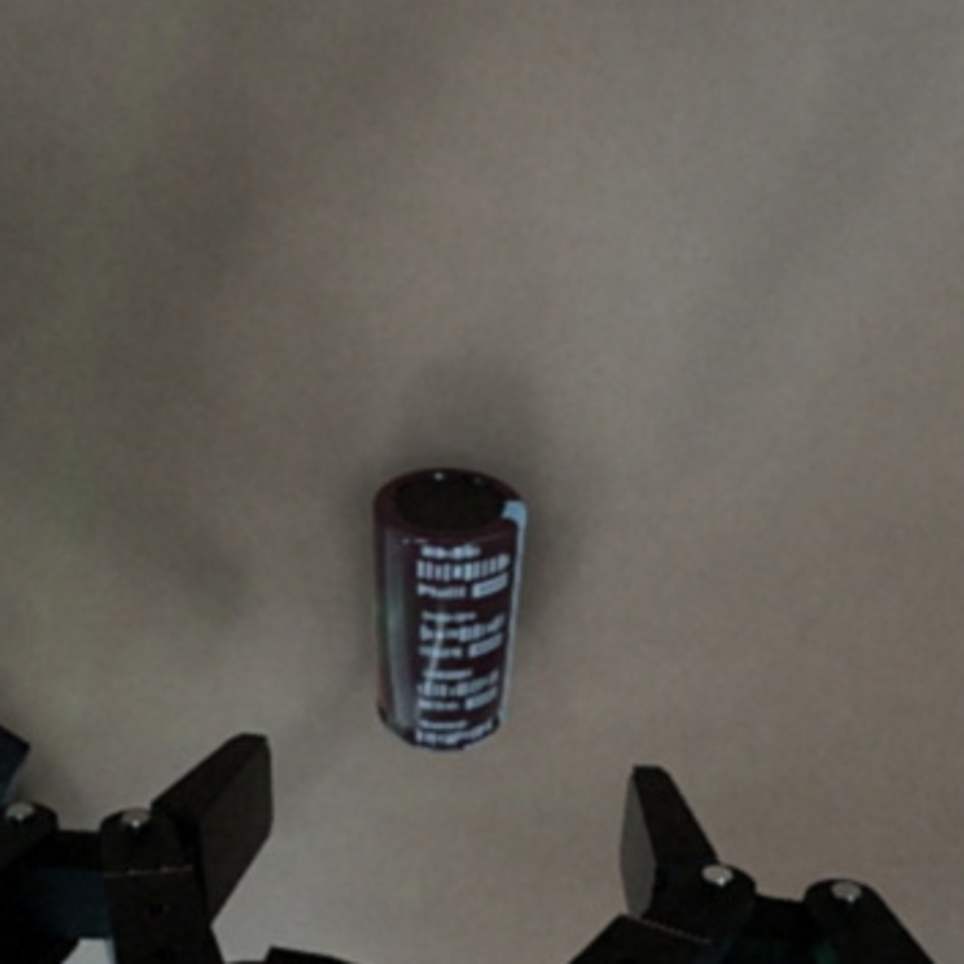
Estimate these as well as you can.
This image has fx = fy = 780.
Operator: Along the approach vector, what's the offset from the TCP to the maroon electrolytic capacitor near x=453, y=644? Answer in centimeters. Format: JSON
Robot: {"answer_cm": 0.8}
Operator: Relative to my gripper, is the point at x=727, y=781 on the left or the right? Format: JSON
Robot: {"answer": "right"}
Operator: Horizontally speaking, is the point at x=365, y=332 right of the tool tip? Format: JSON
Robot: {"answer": false}
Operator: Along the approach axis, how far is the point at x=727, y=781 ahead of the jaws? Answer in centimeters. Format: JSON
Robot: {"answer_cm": 7.5}
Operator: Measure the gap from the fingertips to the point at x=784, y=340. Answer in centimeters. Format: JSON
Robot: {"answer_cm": 12.0}
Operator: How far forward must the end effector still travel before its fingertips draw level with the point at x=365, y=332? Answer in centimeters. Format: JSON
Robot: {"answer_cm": 1.5}
